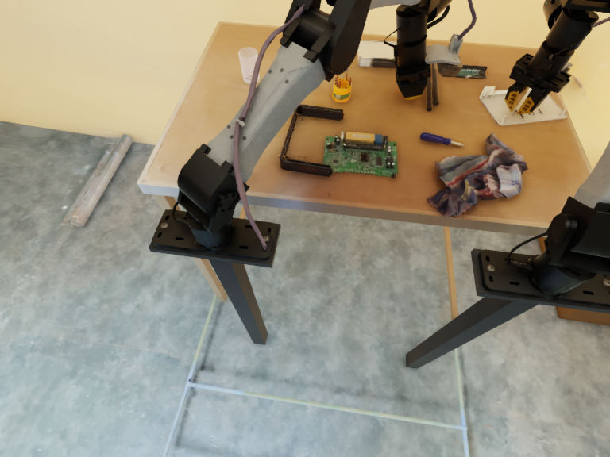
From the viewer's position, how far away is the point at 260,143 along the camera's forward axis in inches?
18.38

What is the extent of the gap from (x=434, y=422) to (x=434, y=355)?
0.784ft

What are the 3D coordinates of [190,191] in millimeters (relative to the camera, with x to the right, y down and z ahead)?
(-158, -51, 456)

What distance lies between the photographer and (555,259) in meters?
0.452

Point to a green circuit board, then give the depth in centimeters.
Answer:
(351,158), 67.5 centimeters

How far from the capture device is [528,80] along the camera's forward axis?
653 mm

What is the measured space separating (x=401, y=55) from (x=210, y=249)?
1.776 feet

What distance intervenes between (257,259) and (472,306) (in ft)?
1.599

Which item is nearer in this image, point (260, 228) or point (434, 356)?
point (260, 228)

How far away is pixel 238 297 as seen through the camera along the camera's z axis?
0.768 metres

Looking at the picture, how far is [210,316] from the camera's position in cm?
117.5

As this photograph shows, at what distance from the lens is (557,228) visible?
0.447m

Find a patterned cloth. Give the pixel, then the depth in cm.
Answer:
(477, 182), 62.3 cm

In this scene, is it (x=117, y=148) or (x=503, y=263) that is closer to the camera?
(x=503, y=263)

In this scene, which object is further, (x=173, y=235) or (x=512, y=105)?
(x=512, y=105)

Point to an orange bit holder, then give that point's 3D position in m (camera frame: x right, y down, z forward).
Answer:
(339, 97), at (0.079, -0.302, 0.761)

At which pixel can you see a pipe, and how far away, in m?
(81, 209), 1.393 m

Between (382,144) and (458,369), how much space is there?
0.845 meters

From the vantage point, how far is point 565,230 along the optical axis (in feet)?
1.423

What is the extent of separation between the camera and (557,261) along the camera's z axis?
1.486ft

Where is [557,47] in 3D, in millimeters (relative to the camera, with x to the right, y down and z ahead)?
(452, -326, 593)
